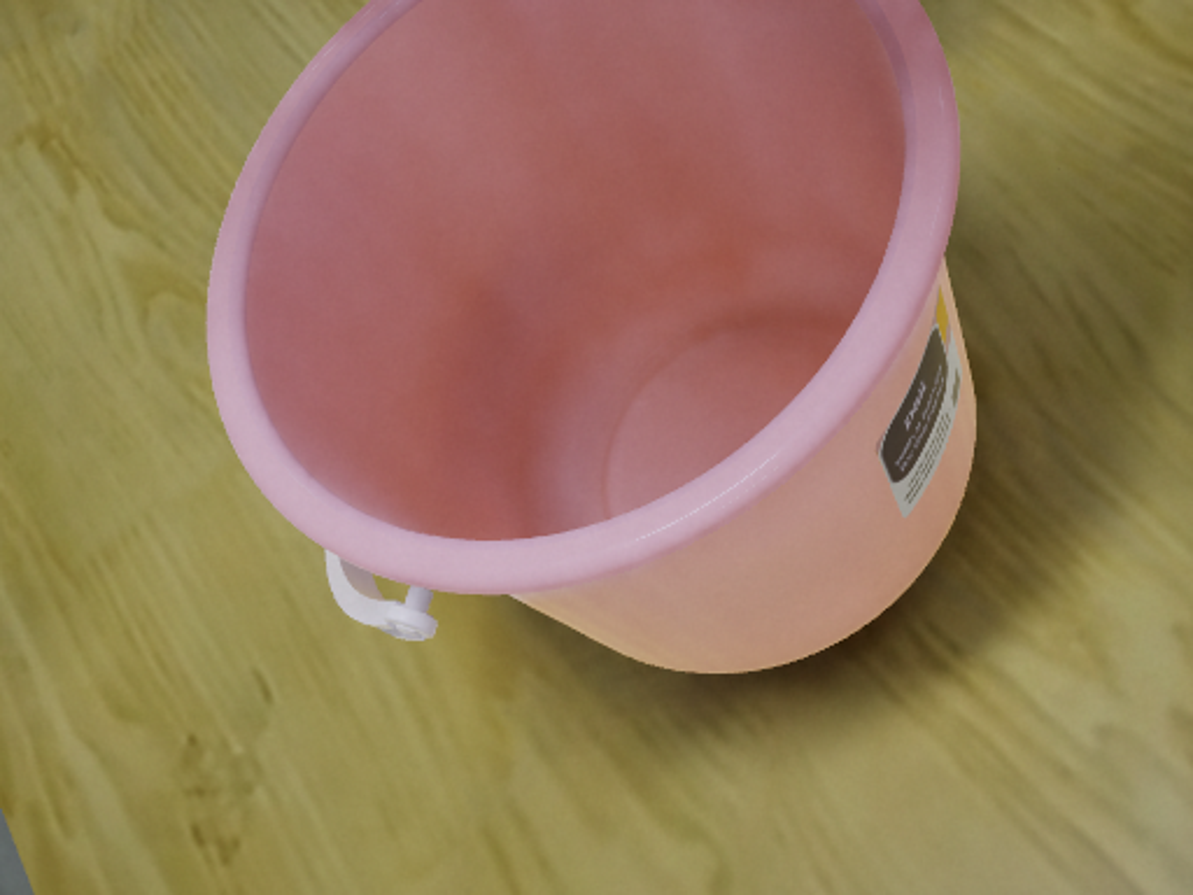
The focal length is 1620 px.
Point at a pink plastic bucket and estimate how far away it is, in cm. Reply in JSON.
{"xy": [688, 343], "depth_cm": 59.1}
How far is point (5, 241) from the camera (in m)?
0.77
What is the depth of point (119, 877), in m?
0.60
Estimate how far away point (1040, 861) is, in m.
0.48
